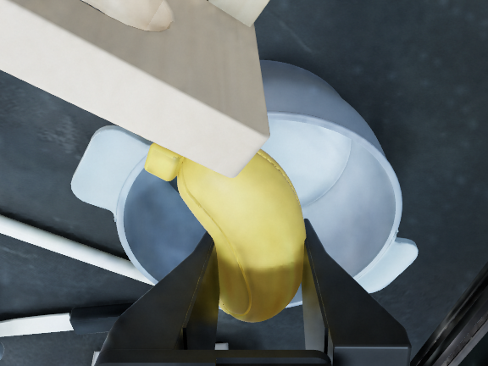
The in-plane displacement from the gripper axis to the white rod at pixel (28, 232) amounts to 125 millimeters left and 34 millimeters down.
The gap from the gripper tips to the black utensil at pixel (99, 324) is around 176 millimeters.
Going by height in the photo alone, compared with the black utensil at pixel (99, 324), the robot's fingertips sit higher.
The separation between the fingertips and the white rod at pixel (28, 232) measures 145 millimeters.
